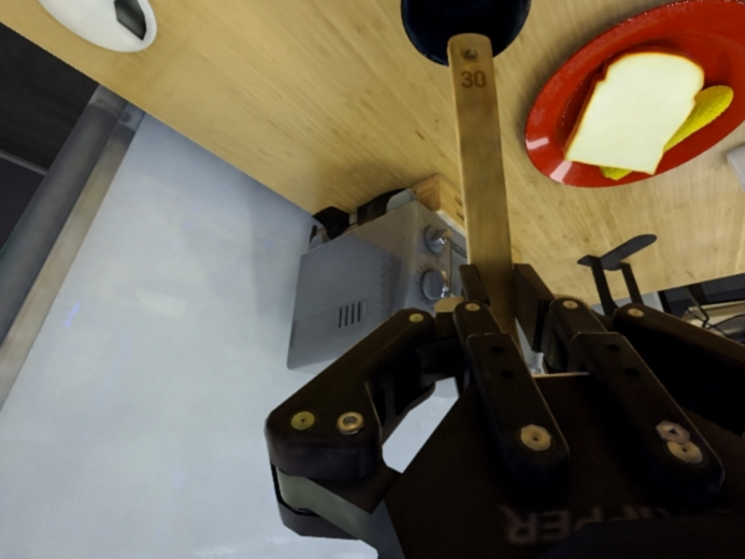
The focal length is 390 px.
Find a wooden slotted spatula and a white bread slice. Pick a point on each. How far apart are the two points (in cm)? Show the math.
Wooden slotted spatula: pixel (482, 103), depth ≈ 20.2 cm
White bread slice: pixel (617, 135), depth ≈ 43.8 cm
Difference in the image plane ≈ 19.6 cm
Depth difference = 43.8 − 20.2 = 23.6 cm
Distance = √(difference in the image plane² + depth difference²) = √(19.6² + 23.6²) = 30.7 cm
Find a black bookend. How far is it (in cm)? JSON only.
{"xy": [609, 309], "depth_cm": 73.0}
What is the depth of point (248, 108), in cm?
44.6
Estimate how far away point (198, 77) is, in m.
0.41
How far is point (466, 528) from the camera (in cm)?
6.1
